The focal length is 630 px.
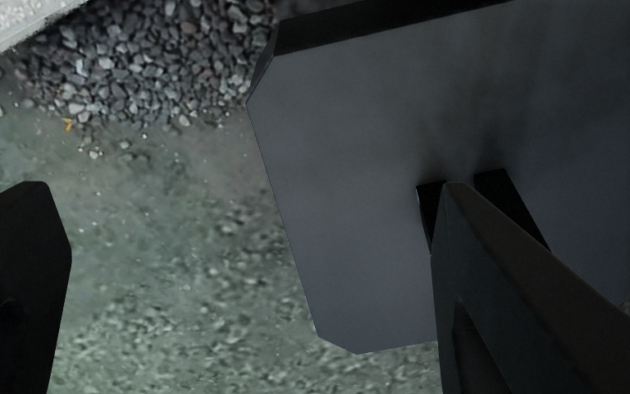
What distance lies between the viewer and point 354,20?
98.8cm

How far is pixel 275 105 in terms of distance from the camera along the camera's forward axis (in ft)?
3.153

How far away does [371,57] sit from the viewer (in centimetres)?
92.3

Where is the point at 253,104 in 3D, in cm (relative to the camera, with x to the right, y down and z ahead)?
(-9.5, -14.1, 96.1)

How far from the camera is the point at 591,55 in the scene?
0.920m

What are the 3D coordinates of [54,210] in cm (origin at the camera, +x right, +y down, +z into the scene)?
(-3.4, 0.2, 8.2)

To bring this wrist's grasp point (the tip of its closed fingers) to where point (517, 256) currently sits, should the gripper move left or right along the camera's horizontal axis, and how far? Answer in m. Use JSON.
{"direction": "right", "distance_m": 0.027}

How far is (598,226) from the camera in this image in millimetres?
1066

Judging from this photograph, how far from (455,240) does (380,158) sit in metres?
0.940

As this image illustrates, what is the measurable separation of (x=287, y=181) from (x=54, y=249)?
94.5 cm

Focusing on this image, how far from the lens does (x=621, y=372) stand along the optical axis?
0.136 feet

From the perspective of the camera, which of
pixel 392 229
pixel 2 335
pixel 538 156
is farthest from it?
pixel 392 229

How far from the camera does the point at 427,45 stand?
914 mm

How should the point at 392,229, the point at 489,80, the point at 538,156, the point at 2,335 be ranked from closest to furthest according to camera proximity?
the point at 2,335 → the point at 489,80 → the point at 538,156 → the point at 392,229

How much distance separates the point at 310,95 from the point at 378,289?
0.387 metres

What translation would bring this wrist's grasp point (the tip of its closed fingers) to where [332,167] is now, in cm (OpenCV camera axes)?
(3.7, -5.0, 93.0)

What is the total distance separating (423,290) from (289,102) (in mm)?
430

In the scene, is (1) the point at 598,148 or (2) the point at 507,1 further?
(1) the point at 598,148

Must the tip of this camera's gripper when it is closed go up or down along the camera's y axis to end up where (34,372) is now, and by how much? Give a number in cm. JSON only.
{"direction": "down", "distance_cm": 1.8}

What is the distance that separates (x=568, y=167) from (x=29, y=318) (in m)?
1.037

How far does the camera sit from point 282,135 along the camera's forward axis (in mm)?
986

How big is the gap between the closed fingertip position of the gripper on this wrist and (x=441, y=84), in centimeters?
89.9

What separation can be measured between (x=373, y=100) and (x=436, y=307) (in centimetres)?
89.1

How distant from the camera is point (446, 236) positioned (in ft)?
0.252

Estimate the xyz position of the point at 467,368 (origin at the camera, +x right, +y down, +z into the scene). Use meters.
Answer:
(0.017, 0.020, 0.071)

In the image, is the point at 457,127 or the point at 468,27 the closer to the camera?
the point at 468,27

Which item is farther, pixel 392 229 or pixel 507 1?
pixel 392 229
